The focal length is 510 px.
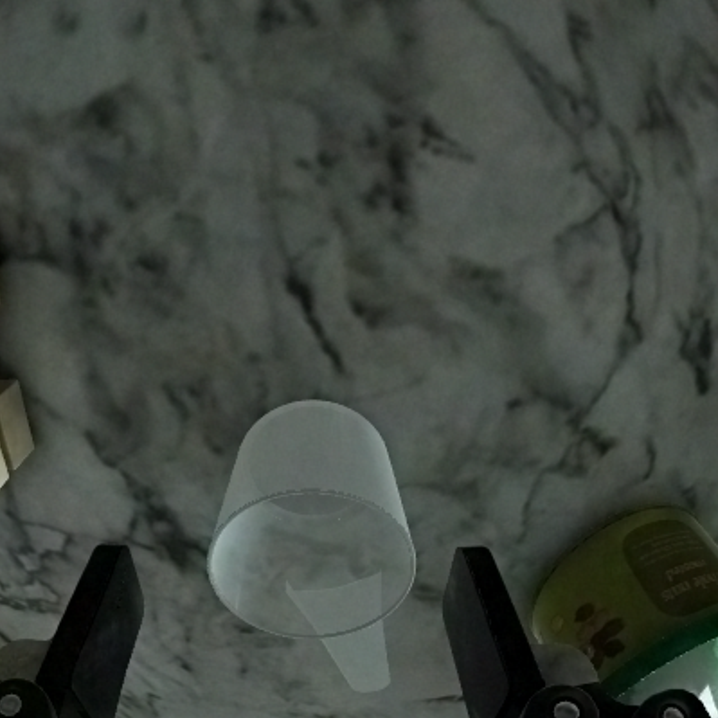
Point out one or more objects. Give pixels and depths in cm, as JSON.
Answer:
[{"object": "translucent measuring cup", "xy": [321, 547], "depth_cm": 14.6}]

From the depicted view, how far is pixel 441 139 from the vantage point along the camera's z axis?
0.12 metres

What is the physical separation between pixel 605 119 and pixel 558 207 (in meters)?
0.03

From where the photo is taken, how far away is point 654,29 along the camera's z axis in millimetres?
111

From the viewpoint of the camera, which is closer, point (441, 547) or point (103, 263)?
point (103, 263)

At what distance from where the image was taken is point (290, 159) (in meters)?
0.12

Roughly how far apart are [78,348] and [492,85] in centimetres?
13.4

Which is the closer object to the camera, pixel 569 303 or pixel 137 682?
pixel 569 303

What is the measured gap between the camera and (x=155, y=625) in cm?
17.2

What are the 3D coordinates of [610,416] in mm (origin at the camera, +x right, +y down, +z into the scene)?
(82, 17, 153)

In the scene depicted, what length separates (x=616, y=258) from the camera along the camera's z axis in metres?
0.14

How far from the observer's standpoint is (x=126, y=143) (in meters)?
0.11

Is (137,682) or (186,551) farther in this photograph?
(137,682)

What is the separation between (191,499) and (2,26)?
0.16m

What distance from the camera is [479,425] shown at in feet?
0.49

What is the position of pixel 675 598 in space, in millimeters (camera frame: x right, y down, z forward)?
(101, 69, 126)

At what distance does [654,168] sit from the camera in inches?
4.96

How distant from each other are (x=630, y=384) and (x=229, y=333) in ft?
0.41
